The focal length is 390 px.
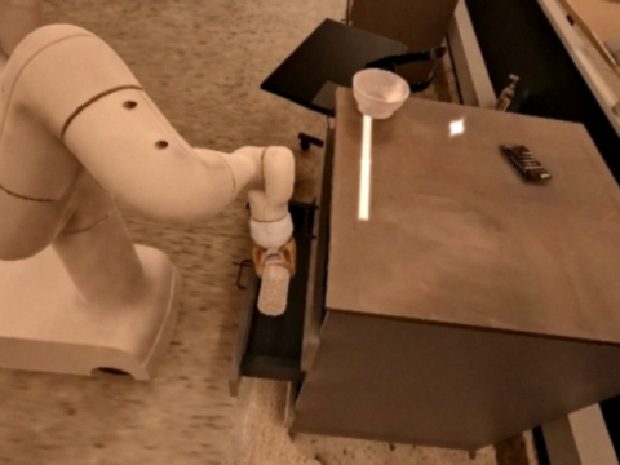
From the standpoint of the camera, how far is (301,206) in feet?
4.017

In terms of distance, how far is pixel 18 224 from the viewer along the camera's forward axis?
561 mm

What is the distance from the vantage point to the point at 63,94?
379 mm

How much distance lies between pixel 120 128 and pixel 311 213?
0.879 metres

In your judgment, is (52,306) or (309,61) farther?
(309,61)

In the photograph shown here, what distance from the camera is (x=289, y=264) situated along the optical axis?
34.81 inches

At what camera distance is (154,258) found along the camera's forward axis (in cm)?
126.4

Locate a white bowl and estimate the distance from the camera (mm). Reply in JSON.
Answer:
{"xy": [375, 100], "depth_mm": 835}

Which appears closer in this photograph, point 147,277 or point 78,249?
point 78,249

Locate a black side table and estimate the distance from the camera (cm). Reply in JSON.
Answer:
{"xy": [299, 83], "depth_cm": 129.1}

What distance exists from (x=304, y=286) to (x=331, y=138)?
0.430m

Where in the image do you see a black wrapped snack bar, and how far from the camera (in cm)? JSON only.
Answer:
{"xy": [521, 159], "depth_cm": 84.1}

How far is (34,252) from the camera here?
660 millimetres

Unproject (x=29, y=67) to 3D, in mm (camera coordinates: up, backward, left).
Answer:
(159, -378, 272)

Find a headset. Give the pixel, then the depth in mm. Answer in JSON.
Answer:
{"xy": [384, 62], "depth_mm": 1275}

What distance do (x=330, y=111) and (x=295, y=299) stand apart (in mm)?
583

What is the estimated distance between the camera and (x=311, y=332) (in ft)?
2.259

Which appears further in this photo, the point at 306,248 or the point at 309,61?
the point at 309,61

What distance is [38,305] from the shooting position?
1.105 meters

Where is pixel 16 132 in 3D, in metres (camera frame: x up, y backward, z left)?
(0.110, -0.430, 0.323)

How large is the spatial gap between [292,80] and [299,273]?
640mm
